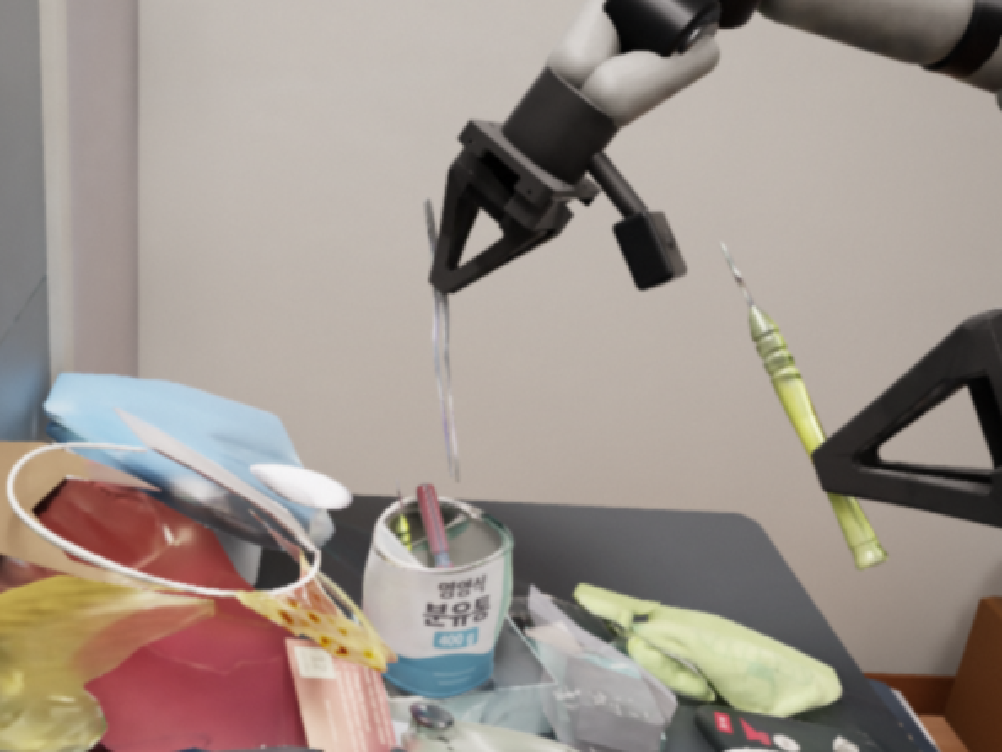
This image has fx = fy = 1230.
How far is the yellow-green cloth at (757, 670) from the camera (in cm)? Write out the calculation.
True size ≈ 16.8 cm
Opposite edges: (619, 636), (841, 691)
Apparent size = √((841 - 619)² + (691 - 636)²) = 229 px
Distance = focal length · true size / apparent size = 1230 · 16.8 / 229 = 90.2 cm
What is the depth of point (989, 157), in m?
1.785
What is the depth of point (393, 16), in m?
1.669
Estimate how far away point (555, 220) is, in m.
0.733
